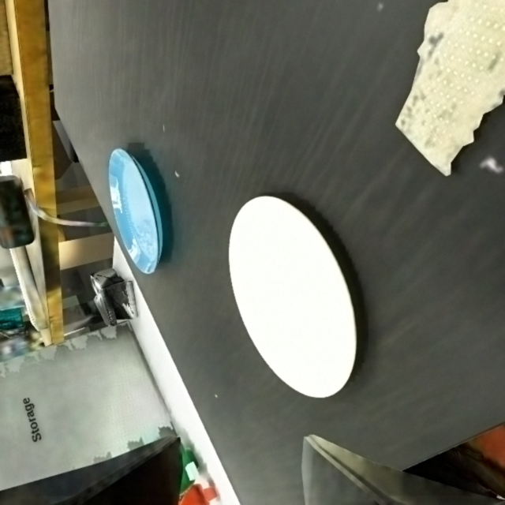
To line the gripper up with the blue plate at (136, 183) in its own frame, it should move 8.7 centimetres to the left and 2.6 centimetres down.
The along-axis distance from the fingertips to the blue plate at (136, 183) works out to 26.8 centimetres.
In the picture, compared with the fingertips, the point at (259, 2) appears higher.
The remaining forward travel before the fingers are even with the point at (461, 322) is 4.1 centimetres.
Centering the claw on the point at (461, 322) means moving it 6.7 centimetres to the right and 0.8 centimetres up.
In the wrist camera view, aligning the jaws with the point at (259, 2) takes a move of 0.5 centimetres to the right and 9.6 centimetres up.
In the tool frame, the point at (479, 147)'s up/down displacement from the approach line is 6.1 centimetres up.
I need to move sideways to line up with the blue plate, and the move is 8.7 centimetres to the left.
